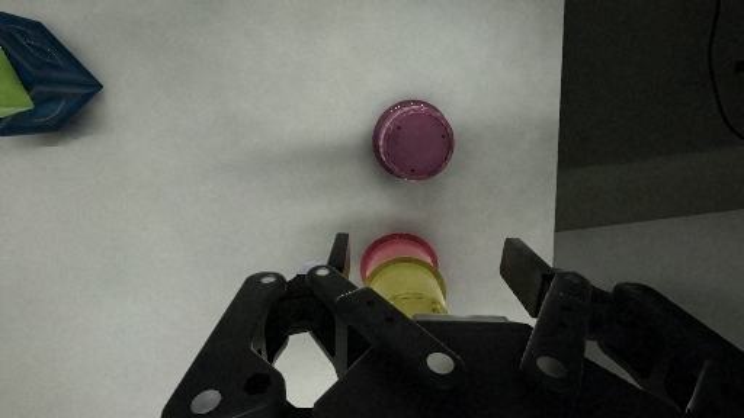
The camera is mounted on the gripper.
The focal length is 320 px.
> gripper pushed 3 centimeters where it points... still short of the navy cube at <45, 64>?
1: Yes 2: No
1
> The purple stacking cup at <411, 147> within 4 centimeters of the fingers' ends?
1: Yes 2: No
2
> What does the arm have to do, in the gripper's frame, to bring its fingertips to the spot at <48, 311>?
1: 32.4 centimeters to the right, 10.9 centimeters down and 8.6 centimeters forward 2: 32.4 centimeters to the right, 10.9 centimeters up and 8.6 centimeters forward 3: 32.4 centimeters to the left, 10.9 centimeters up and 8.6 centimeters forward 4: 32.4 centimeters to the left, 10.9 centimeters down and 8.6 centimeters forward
4
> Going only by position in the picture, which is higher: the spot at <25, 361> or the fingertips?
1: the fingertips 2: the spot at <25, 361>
1
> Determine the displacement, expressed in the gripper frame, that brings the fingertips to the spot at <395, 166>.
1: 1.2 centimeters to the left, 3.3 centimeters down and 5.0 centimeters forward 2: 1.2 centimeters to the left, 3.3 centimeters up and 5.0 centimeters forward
2
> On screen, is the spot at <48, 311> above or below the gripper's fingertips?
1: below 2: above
1
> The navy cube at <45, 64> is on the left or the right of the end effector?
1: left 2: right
1
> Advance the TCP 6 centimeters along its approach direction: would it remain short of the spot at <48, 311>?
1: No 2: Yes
2
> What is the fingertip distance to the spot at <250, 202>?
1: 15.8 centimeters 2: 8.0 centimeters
1
